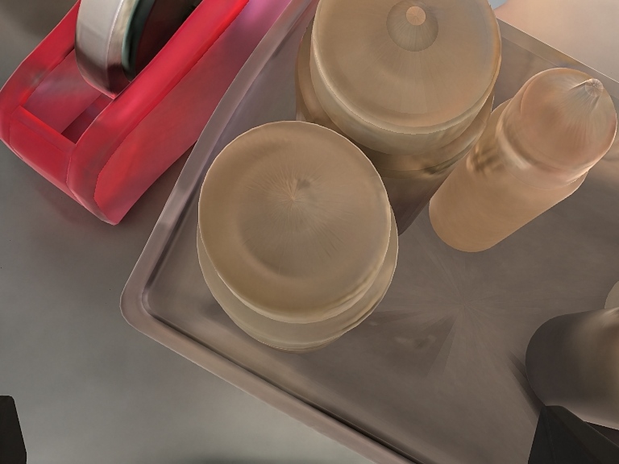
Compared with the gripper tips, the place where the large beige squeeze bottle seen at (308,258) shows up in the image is higher.
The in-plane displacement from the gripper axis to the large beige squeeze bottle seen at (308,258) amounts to 0.5 centimetres to the right and 1.7 centimetres down.
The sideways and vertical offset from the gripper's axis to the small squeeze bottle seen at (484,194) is 7.5 centimetres to the right and 4.4 centimetres down.
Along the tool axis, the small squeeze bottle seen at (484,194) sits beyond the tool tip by 17.1 centimetres.
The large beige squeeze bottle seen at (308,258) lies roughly 8.1 centimetres from the fingertips.
